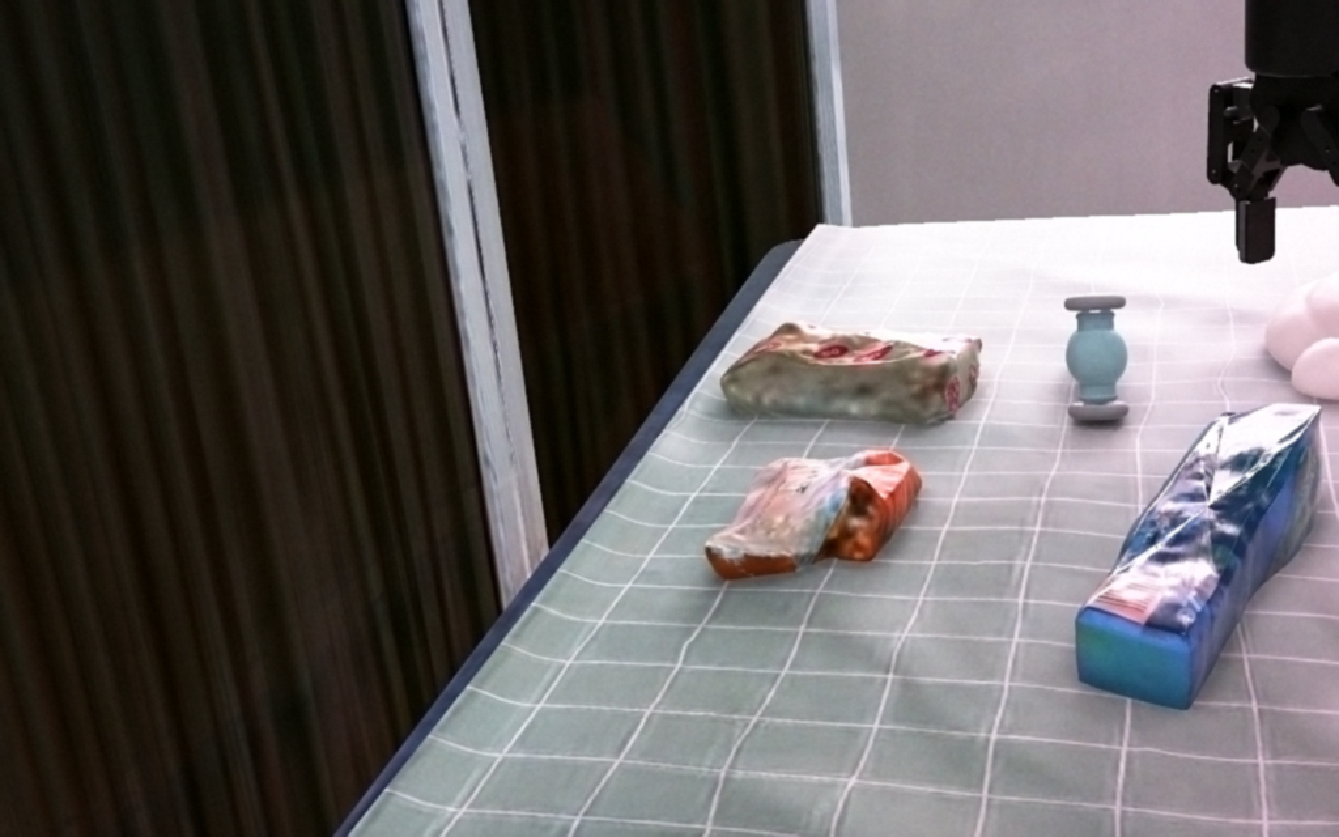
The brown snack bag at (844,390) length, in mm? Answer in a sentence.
The estimated length of the brown snack bag at (844,390) is 150 millimeters.
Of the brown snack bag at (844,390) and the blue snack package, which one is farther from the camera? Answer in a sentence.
For the blue snack package versus the brown snack bag at (844,390), the deeper object is the brown snack bag.
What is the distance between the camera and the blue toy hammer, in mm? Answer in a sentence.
In this image, the depth of the blue toy hammer is roughly 880 millimeters.
